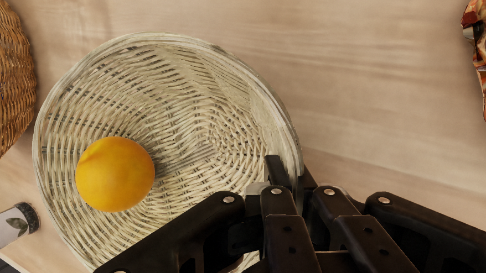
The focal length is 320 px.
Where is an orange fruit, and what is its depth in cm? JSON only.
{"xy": [103, 173], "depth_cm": 21.2}
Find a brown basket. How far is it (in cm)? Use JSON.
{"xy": [15, 115], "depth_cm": 33.4}
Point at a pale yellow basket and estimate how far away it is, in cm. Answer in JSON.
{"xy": [229, 82], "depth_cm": 16.5}
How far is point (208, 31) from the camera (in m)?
0.238
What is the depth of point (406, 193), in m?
0.204
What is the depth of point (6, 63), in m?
0.306
